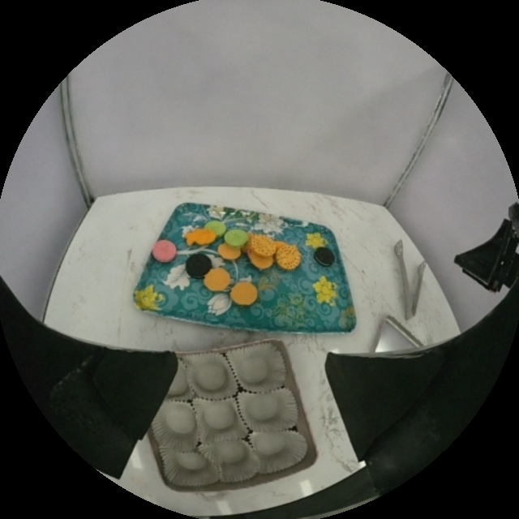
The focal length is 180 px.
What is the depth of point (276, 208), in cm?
46.5
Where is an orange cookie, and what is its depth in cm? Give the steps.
Pixel: (248, 297)
Opposite edges: (230, 293), (257, 293)
Apparent size = 257 - 230 = 27 px
Real size: about 4.2 cm
Depth = focal length * real size / apparent size = 180 * 4.2 / 27 = 28.0 cm
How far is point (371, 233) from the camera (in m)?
0.499
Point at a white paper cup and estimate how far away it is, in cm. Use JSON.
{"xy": [285, 413], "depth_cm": 18.1}
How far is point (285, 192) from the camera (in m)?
0.529
